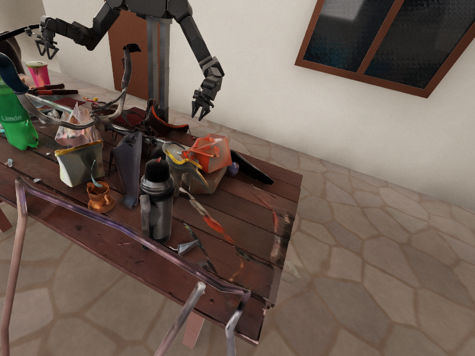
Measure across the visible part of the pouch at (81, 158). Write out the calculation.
True size: about 13.4 cm
Edges: (78, 145), (86, 181)
Size in the image = sqrt((86 - 78)^2 + (181 - 145)^2) = 37 px
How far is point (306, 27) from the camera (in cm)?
215.9
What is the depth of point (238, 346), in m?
1.18
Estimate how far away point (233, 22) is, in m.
2.38
